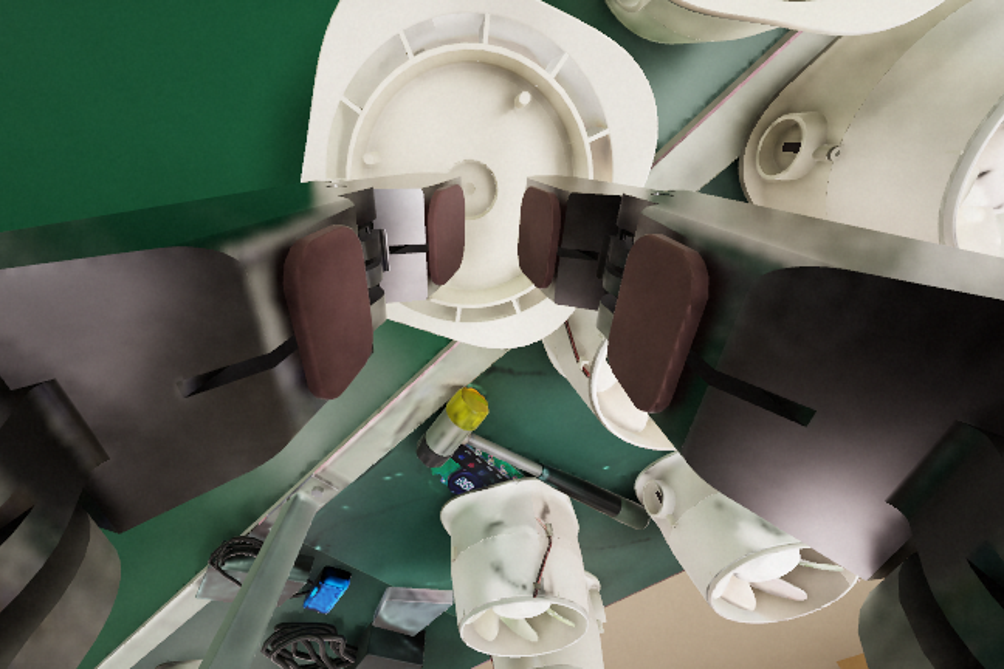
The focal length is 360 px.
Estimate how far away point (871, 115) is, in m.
0.170
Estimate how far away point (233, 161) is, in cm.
23.9
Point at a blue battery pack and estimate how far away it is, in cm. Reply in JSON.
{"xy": [333, 579], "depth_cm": 43.3}
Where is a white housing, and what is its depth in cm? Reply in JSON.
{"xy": [519, 579], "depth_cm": 29.5}
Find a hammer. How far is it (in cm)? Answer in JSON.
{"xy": [457, 434], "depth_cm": 30.0}
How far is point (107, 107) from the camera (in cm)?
22.4
